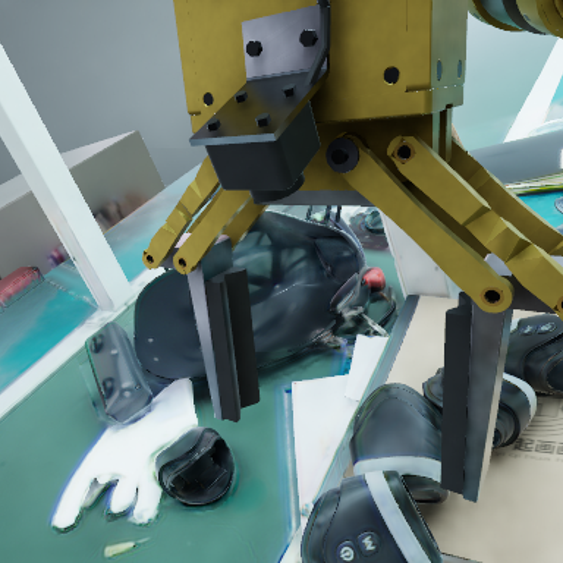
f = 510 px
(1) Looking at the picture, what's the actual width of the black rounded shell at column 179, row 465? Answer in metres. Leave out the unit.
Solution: 0.055
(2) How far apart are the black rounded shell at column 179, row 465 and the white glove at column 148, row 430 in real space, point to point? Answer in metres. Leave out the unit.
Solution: 0.093
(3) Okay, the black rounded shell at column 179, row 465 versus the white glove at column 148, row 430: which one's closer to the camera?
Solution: black rounded shell
